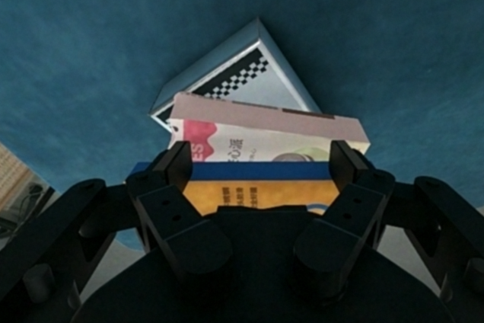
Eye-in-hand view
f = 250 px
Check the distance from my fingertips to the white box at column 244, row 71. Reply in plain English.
Something like 76mm.
